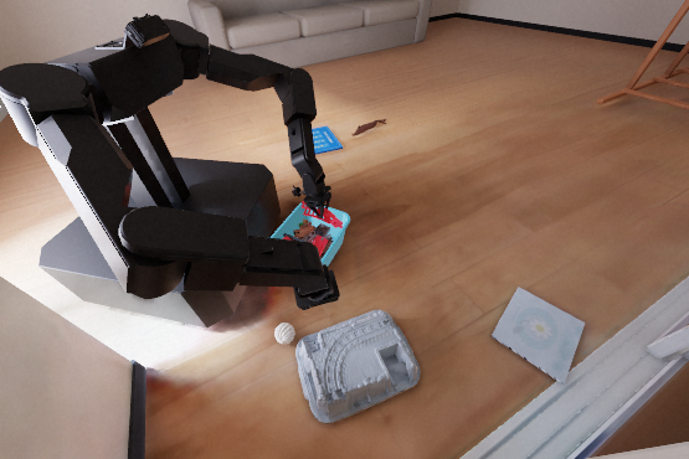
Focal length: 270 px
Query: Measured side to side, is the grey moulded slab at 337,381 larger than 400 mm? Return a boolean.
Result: false
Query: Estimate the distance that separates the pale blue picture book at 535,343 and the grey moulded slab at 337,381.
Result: approx. 597 mm
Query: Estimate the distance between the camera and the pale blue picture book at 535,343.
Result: approx. 797 mm
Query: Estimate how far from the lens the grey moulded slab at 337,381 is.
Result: approx. 698 mm
